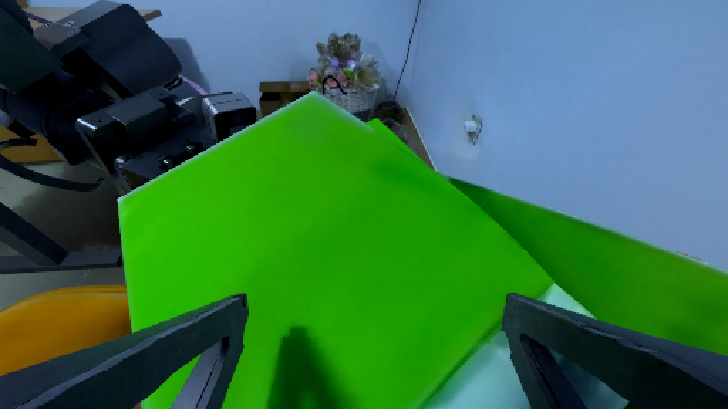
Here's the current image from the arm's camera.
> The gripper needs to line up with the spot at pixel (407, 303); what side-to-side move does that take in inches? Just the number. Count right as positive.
0.6
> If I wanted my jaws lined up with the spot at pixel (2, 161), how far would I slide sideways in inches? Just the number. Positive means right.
-9.5
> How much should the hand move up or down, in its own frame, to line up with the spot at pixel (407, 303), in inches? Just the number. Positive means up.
-0.6
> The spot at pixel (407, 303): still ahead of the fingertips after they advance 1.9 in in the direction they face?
No
